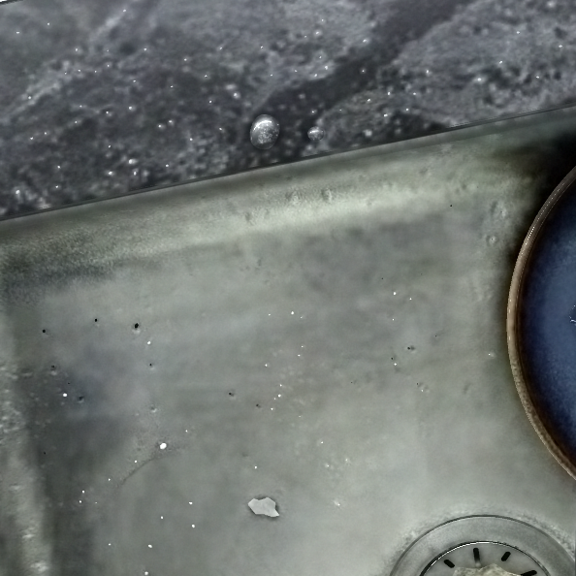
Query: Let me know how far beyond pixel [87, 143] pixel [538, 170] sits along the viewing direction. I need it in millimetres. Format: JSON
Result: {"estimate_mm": 116}
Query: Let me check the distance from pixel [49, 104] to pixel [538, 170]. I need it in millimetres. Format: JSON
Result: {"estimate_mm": 257}
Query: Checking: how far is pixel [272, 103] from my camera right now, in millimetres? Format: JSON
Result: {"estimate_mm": 398}
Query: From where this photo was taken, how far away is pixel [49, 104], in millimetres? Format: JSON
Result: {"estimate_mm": 408}
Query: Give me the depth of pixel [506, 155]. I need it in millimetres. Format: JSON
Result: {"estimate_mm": 520}
